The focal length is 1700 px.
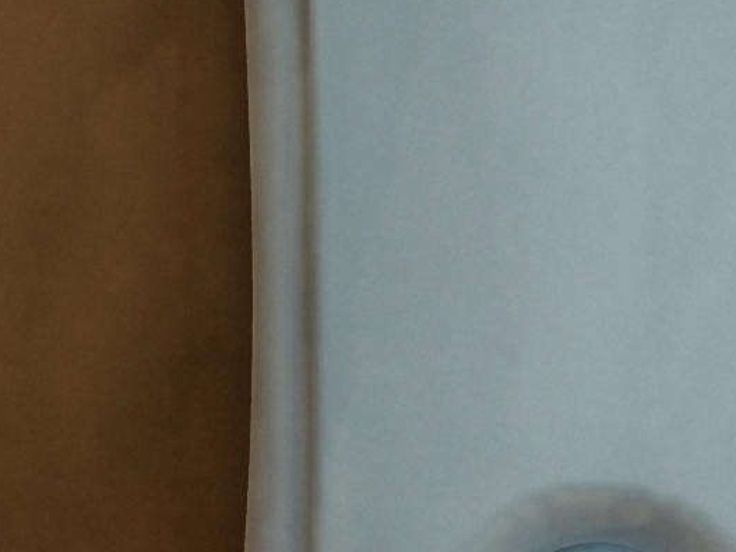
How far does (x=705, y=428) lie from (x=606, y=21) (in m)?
0.025

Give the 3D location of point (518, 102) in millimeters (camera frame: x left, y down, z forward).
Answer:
(-9, -10, 102)

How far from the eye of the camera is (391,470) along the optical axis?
0.345 feet

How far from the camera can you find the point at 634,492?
104mm

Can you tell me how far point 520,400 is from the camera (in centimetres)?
10.4

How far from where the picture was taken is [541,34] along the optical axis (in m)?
0.102

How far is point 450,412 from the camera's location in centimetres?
10.4

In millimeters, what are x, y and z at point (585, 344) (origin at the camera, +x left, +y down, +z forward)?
(-13, 4, 103)

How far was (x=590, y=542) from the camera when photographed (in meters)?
0.106

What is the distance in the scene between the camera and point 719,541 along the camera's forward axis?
0.341ft

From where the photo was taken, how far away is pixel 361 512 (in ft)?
0.347

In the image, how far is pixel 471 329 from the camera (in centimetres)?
10.4

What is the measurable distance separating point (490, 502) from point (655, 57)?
0.095 feet

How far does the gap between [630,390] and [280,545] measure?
0.96 inches

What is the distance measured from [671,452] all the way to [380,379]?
0.018m

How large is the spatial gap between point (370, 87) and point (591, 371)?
0.022 meters

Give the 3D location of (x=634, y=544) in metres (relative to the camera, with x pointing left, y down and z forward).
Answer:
(-0.017, 0.017, 0.106)
